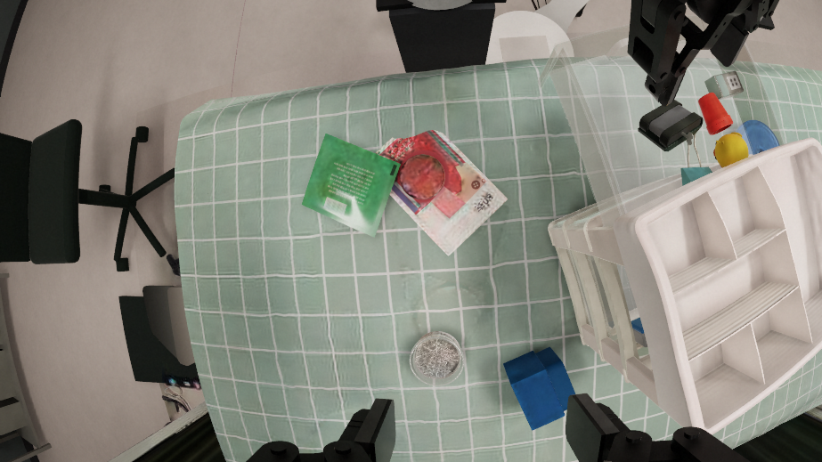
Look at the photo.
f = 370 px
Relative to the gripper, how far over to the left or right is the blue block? 80 mm to the right
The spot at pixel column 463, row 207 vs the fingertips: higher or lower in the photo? higher
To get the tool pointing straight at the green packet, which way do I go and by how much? 117 mm to the left, 125 mm up
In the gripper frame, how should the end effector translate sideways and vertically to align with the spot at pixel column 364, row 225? 114 mm to the left, 82 mm up
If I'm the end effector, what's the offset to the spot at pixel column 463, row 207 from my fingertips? 2 mm to the left, 103 mm up, 277 mm forward
